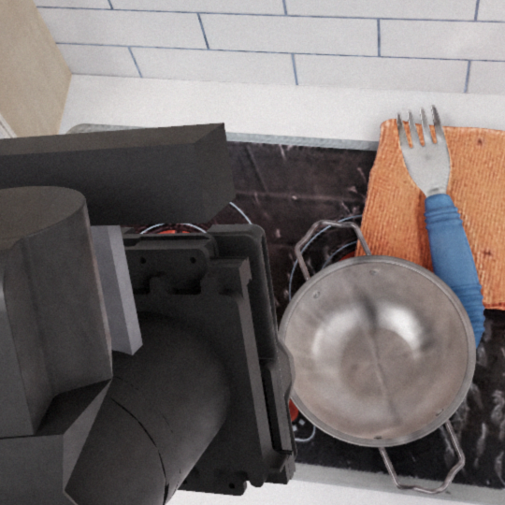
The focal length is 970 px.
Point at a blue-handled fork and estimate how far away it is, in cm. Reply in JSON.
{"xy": [420, 160], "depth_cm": 54.4}
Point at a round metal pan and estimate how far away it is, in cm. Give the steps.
Pixel: (402, 351)
Edges: (323, 431), (438, 277)
Size in pixels = √((438 − 323)² + (431 − 277)²) = 192 px
Real size ≈ 9.7 cm
Distance = focal length × real size ÷ size in pixels = 970 × 9.7 ÷ 192 = 49.0 cm
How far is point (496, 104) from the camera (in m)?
0.564
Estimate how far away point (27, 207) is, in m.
0.268
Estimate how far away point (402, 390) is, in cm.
50.2
